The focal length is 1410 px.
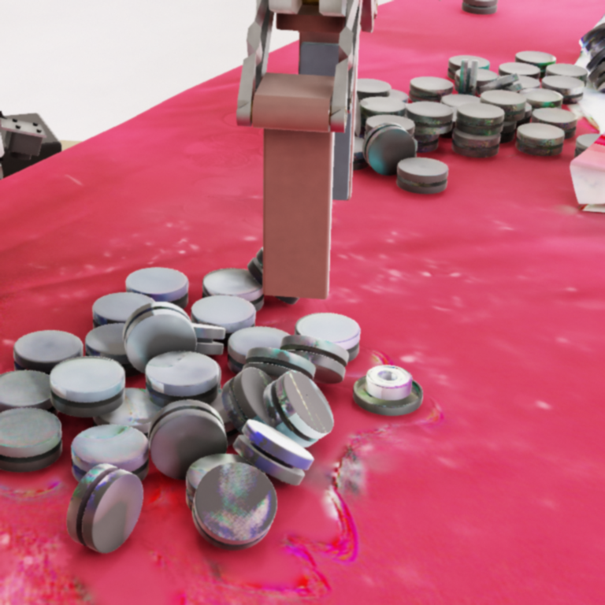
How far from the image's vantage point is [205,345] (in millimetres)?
681

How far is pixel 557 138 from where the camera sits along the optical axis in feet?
3.213

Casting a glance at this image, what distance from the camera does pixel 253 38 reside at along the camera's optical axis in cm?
41.6

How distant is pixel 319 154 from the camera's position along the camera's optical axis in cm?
43.1

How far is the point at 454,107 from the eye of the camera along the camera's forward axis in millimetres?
1027

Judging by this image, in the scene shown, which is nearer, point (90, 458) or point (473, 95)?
point (90, 458)

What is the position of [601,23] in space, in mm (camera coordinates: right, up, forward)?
(256, 240, 1213)

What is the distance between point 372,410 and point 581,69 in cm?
55.2

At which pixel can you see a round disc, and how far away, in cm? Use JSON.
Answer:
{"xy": [387, 380], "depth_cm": 66.9}

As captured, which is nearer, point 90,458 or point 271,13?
point 271,13

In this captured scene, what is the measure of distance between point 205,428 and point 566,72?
624 millimetres

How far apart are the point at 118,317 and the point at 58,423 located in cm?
10.3

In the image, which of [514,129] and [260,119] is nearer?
[260,119]

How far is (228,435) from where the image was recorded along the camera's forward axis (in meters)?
0.632

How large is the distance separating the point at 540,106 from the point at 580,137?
0.076 m

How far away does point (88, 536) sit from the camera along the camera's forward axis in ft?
1.788

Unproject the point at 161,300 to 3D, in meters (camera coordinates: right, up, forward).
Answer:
(-0.073, 0.001, 0.738)

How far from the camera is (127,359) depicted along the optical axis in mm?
678
